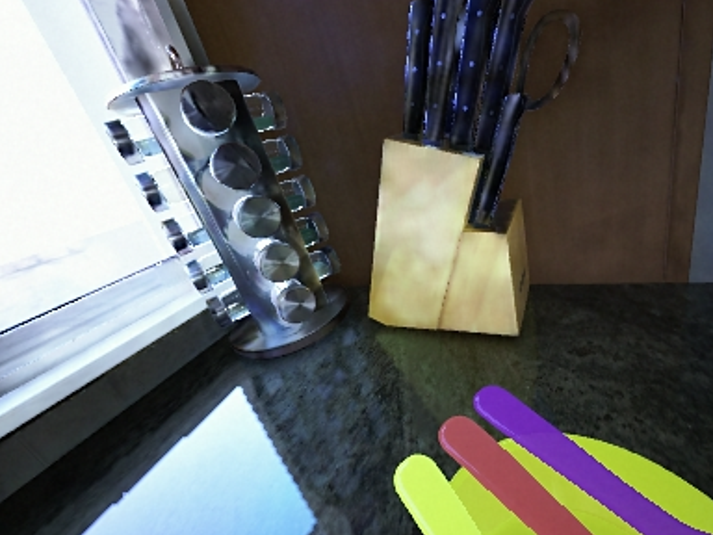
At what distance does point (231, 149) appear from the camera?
1.041 ft

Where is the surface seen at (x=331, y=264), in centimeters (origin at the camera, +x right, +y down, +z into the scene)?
(-3.7, -0.4, 47.7)

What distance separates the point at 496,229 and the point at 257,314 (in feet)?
1.016

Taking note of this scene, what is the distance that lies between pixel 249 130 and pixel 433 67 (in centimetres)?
22.4

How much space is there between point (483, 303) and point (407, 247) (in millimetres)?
96

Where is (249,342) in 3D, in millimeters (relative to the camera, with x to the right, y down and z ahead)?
(-141, 100, 431)

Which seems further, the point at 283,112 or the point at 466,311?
the point at 283,112

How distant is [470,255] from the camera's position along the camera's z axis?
0.933 feet

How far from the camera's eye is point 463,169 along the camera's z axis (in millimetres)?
251

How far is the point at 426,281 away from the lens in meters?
0.325

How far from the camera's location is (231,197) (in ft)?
1.214

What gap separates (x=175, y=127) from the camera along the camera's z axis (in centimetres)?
33.3

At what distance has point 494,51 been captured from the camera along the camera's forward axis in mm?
215

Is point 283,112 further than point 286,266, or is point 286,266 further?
point 283,112

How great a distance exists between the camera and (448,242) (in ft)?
0.950

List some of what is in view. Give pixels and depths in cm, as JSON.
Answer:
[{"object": "pinkish-red plastic table knife", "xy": [472, 454], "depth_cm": 14.8}, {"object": "wooden knife block", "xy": [427, 221], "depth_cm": 29.1}]

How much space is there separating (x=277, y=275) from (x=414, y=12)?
0.283m

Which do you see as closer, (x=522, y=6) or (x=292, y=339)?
(x=522, y=6)
